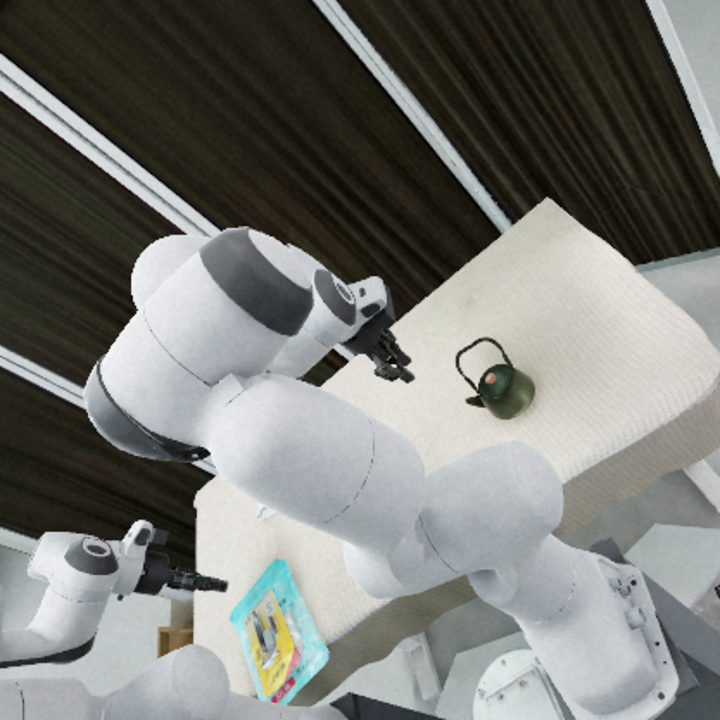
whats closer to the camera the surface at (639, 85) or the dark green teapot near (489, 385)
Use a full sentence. Looking at the surface at (639, 85) and the dark green teapot near (489, 385), what sits nearer the lens is the dark green teapot near (489, 385).
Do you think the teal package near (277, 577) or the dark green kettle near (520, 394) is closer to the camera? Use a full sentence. Of the teal package near (277, 577) and the dark green kettle near (520, 394), the camera is closer to the dark green kettle.
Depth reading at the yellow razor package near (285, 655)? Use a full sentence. The camera sees the yellow razor package near (285, 655) at a depth of 1132mm.
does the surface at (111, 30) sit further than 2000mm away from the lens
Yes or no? no
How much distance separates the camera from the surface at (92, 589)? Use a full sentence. From where the picture was taken, the surface at (92, 589) is about 989mm away.
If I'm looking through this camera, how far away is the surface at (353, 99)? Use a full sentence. The estimated depth of the surface at (353, 99) from the camera is 1528mm.
